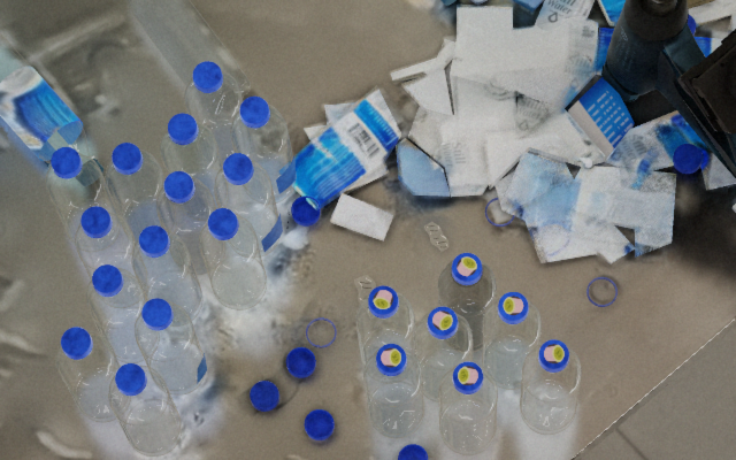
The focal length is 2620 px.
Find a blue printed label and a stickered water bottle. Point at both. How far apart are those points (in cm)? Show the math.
Blue printed label: at (352, 155), depth ≈ 267.4 cm
Stickered water bottle: at (543, 412), depth ≈ 249.5 cm
Offset across the image ≈ 30.9 cm
Depth offset = 267.4 - 249.5 = 17.9 cm
Total distance = sqrt(offset across the image^2 + depth offset^2) = sqrt(30.9^2 + 17.9^2) = 35.7 cm
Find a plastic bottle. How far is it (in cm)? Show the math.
Pixel: (186, 372)
Edges: (143, 356), (196, 335)
Size in pixels = sqrt((196 - 143)^2 + (356 - 335)^2) = 57 px
True size ≈ 5.4 cm
Depth = focal length * true size / size in pixels = 2620 * 5.4 / 57 = 248.2 cm
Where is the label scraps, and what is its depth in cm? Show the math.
Pixel: (568, 228)
Edges: (500, 202), (672, 227)
Size in pixels = sqrt((672 - 500)^2 + (227 - 202)^2) = 174 px
True size ≈ 17.5 cm
Depth = focal length * true size / size in pixels = 2620 * 17.5 / 174 = 263.5 cm
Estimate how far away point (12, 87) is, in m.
2.661
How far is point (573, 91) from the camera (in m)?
2.684
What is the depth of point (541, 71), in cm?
269.4
